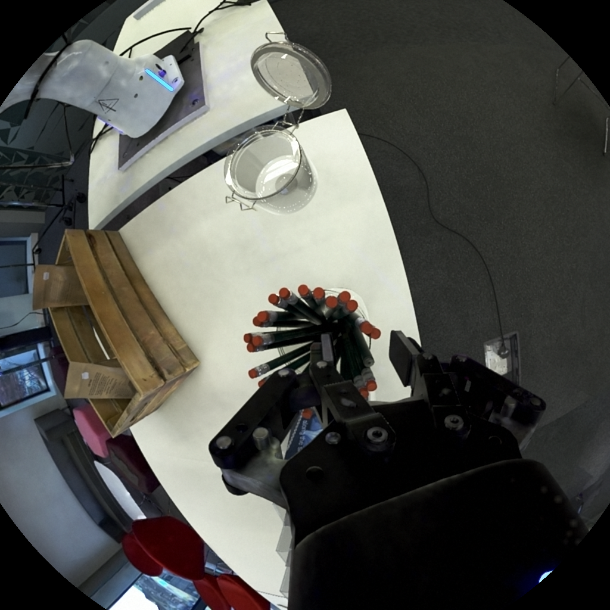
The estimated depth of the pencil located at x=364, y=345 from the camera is 0.18 meters.
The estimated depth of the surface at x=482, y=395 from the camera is 0.09 meters.
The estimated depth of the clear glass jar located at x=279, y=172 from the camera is 0.32 meters.
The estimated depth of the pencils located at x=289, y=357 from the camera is 0.20 meters.
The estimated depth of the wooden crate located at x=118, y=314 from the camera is 0.33 meters.
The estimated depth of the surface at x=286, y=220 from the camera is 0.34 meters.
